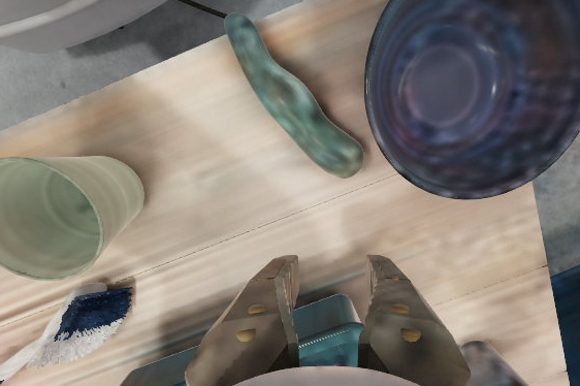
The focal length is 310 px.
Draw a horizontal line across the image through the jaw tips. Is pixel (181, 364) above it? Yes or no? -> No.
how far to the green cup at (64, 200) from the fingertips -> 235 millimetres.
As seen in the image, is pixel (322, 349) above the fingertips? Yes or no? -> No.
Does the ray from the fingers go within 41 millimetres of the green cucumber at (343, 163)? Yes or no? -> No.
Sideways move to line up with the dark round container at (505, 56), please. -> Right by 132 millimetres.
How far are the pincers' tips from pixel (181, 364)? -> 205 millimetres.
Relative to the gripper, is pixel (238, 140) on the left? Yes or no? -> Yes.
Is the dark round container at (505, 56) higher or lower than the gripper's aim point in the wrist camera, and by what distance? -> Up by 131 millimetres.
